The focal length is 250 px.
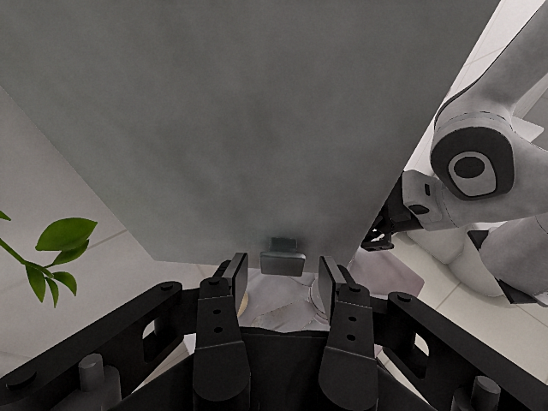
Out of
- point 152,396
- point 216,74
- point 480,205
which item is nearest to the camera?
point 152,396

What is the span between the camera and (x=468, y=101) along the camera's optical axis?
0.371m

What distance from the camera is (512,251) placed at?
49.1 cm

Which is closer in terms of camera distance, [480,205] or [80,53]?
[80,53]

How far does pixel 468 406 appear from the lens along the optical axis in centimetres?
6.3

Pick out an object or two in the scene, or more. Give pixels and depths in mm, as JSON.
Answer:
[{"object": "hanging plant", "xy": [74, 238], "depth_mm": 135}]

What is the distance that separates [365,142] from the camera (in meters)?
0.093

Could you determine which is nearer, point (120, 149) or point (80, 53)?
point (80, 53)

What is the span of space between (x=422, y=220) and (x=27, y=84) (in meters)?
0.480

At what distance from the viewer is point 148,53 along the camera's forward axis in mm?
74

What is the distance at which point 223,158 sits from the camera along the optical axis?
10.5cm

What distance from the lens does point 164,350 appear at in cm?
9.5

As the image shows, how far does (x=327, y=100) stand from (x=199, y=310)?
8.0cm

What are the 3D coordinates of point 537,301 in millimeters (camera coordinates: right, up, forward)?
(522, -191, 488)

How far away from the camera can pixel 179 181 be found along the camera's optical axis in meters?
0.119

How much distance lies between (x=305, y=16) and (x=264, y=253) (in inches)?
4.27

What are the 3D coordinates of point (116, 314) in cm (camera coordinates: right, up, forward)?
(-5.3, -3.7, 8.4)

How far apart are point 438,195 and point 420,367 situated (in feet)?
1.264
